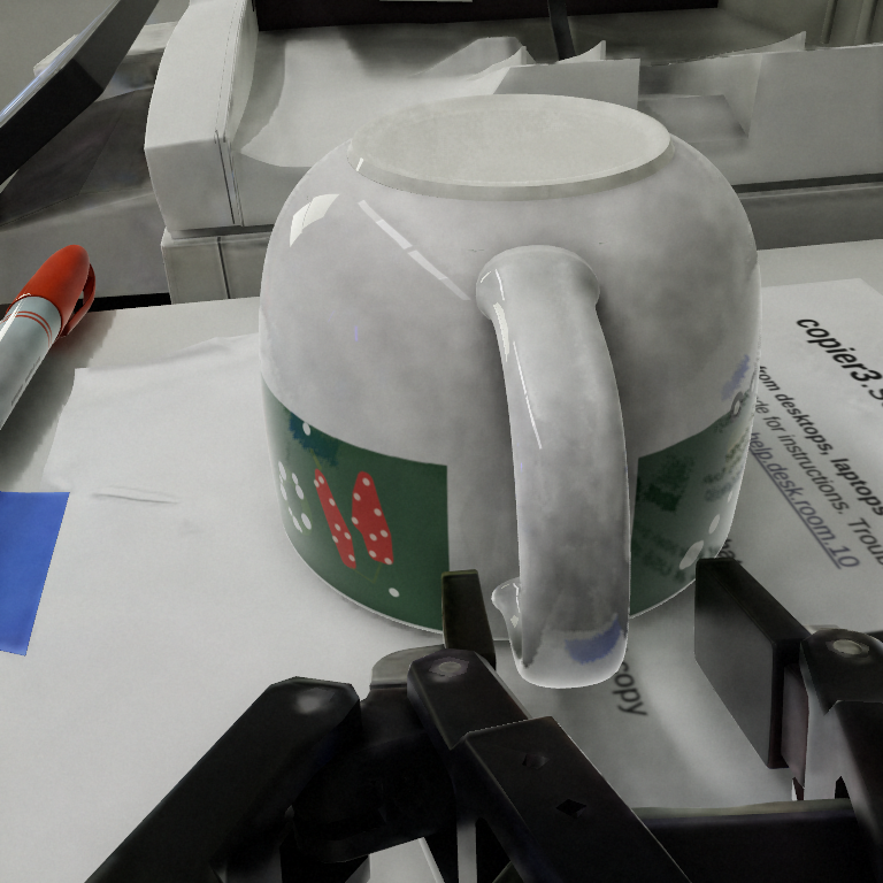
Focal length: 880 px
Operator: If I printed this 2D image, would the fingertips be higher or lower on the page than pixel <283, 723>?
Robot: Higher
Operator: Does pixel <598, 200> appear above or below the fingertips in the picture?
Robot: Above
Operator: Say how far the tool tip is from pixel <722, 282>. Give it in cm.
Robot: 6.7 cm
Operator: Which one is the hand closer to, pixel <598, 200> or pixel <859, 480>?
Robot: Pixel <598, 200>
